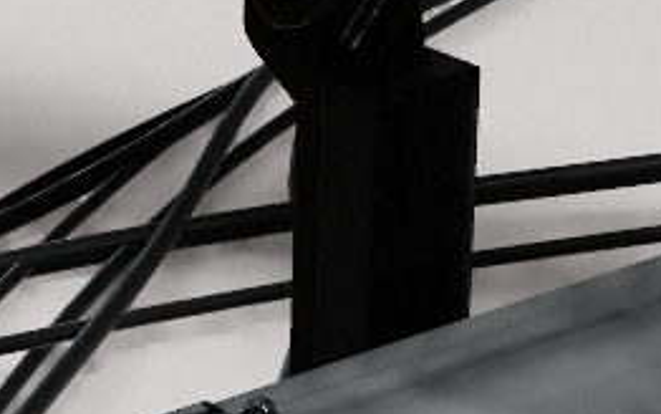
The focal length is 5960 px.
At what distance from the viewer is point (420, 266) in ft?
2.630

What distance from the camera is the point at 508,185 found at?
5.465 feet

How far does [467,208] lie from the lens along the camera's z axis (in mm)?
806

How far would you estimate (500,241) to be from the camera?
5.460ft

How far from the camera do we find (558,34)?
1838 millimetres

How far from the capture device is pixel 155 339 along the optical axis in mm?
1589

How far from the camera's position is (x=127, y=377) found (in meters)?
1.563
